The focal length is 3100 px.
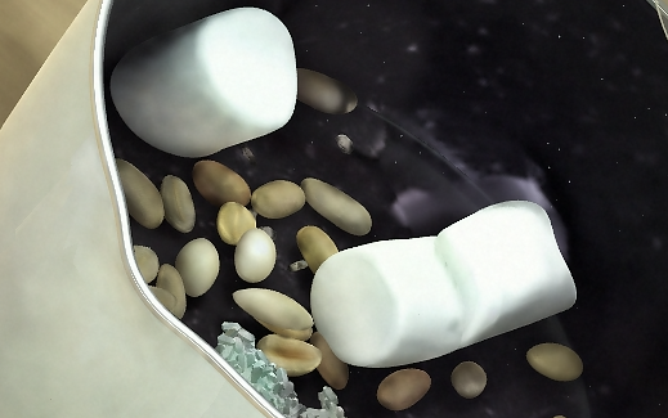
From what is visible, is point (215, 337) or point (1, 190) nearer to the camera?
point (1, 190)

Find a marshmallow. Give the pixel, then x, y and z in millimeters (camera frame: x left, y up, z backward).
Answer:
(390,284), at (-12, -16, -659)

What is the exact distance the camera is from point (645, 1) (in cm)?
67.2

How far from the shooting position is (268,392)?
2.114 feet

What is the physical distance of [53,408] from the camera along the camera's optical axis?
23.59 inches

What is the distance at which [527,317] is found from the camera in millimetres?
682

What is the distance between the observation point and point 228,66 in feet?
2.17

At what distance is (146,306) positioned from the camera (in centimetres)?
56.4

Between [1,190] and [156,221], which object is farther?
[156,221]

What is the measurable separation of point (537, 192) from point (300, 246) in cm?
6.4

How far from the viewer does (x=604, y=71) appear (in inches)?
27.08

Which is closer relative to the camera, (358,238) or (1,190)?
(1,190)

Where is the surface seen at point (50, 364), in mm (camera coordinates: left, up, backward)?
(54, -30, -596)

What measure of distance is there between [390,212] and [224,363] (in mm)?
154

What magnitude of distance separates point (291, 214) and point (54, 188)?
0.356 ft

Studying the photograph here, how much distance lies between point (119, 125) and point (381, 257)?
68 millimetres

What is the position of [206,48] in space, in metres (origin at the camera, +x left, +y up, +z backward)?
(0.027, 0.034, -0.661)

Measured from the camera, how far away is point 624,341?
70.2 cm
